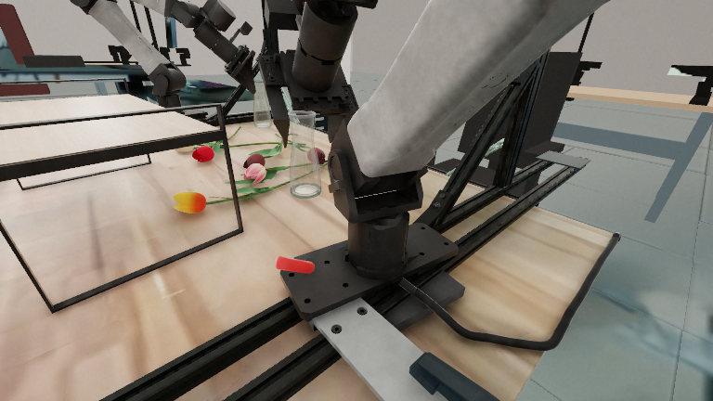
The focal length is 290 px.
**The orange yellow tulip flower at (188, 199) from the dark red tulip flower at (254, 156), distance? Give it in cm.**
20

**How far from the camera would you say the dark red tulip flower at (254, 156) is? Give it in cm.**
62

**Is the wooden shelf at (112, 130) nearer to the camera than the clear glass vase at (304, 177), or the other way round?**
wooden shelf

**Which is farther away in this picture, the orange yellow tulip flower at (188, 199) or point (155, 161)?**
point (155, 161)

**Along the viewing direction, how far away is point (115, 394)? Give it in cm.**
20

